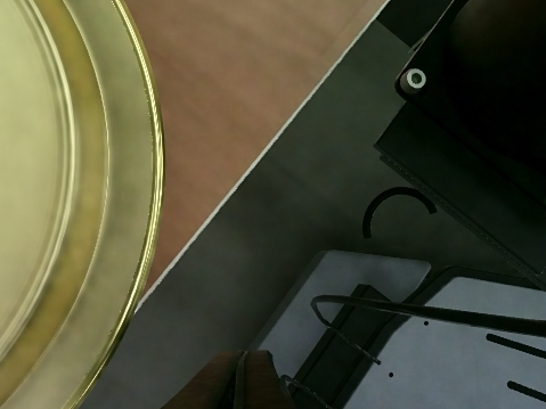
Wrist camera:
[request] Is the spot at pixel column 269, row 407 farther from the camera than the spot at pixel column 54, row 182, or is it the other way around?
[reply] the spot at pixel column 54, row 182
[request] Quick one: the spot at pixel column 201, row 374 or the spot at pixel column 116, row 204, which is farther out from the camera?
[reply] the spot at pixel column 116, row 204
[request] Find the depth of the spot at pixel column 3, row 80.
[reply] 12 cm
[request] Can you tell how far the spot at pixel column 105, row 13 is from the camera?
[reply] 12 cm
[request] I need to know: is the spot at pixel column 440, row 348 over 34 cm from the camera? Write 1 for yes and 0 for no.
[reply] 1
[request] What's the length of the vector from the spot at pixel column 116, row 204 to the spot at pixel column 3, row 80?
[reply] 3 cm
